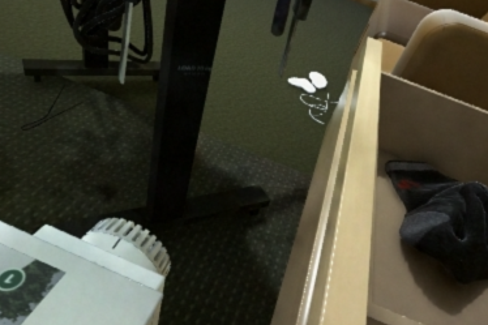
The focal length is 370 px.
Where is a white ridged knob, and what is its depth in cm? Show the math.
Location: (162, 266)
Edges: (99, 222), (170, 261)
Apparent size = sqrt((170 - 99)^2 + (261 - 222)^2) = 81 px
Actual size ≈ 5.4 cm
Depth = focal length * actual size / apparent size = 370 * 5.4 / 81 = 24.7 cm
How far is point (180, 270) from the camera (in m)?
0.882
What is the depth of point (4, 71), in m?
1.280
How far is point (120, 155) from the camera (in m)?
1.119
